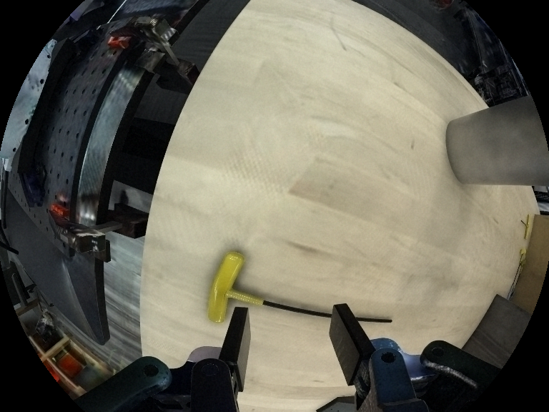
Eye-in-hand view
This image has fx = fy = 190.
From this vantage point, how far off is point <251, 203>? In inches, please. I'd estimate 6.7in.
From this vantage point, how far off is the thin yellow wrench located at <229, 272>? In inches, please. I'd estimate 6.3in.
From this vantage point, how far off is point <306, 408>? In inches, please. I'd estimate 7.8in.
